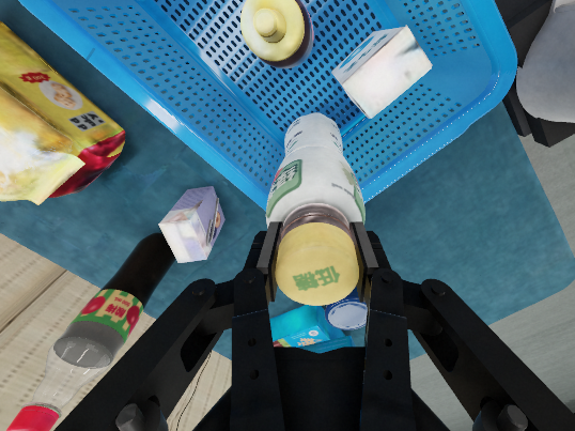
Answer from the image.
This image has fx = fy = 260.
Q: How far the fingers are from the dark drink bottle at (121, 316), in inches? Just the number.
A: 11.8
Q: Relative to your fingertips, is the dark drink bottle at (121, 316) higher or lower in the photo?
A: lower
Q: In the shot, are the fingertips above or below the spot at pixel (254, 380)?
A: above
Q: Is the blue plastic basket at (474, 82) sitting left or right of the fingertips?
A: right
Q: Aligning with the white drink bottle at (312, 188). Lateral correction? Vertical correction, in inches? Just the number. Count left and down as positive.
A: (+0.1, -1.1)
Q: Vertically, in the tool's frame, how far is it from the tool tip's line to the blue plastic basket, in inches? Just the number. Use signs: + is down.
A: -2.8
